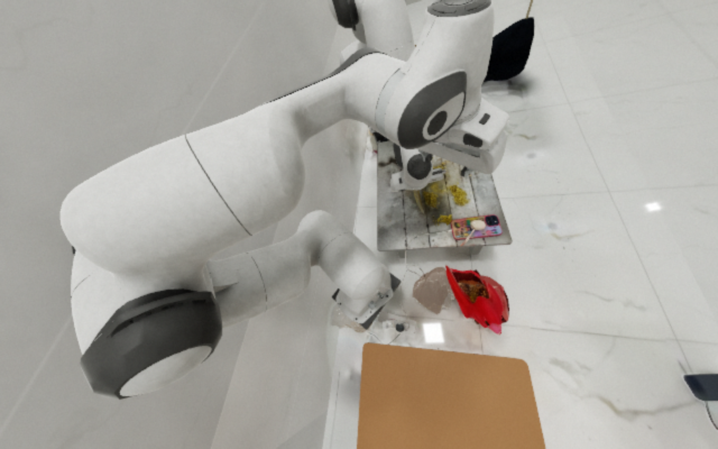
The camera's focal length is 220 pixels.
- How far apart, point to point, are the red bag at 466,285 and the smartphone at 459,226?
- Just about 250 mm.
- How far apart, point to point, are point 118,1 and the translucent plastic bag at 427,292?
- Just about 1023 mm.
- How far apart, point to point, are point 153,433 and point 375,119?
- Just about 609 mm.
